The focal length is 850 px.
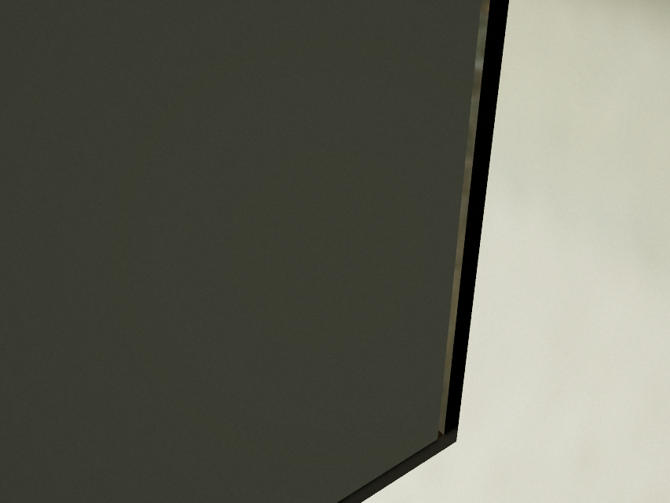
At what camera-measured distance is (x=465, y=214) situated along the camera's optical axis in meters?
2.430

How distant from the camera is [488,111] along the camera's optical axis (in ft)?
7.428

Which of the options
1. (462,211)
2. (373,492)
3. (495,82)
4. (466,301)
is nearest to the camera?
(495,82)

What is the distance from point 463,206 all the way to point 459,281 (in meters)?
0.263

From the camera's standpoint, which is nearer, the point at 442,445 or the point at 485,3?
the point at 485,3

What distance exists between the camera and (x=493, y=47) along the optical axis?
2155 mm

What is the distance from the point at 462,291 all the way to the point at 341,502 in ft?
2.611

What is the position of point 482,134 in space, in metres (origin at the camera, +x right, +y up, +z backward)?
(0.400, 0.316, -2.295)

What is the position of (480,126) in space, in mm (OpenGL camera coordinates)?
(390, 336, -2271)

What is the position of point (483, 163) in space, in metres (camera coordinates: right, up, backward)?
(0.413, 0.244, -2.359)

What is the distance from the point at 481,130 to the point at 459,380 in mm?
942

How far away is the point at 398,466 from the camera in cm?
285.9

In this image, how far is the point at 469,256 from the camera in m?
2.531

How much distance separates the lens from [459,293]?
259.4 centimetres

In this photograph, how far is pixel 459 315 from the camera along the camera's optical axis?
8.704 feet

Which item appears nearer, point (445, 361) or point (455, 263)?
point (455, 263)

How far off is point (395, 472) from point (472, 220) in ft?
3.132

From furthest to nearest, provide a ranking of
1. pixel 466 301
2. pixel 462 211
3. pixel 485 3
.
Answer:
pixel 466 301 → pixel 462 211 → pixel 485 3

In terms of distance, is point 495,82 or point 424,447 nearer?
point 495,82

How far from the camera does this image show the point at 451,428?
296.6 cm

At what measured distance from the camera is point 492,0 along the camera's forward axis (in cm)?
207.0

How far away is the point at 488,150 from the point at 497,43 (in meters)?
0.312

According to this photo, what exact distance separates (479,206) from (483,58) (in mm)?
464
